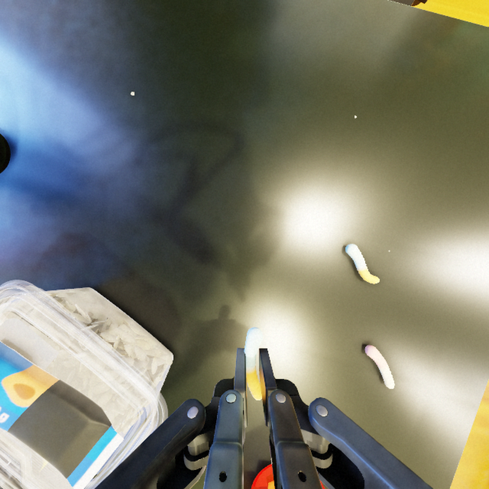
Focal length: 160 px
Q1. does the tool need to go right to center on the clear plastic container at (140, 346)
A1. no

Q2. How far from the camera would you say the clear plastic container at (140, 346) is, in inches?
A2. Somewhere near 7 inches.

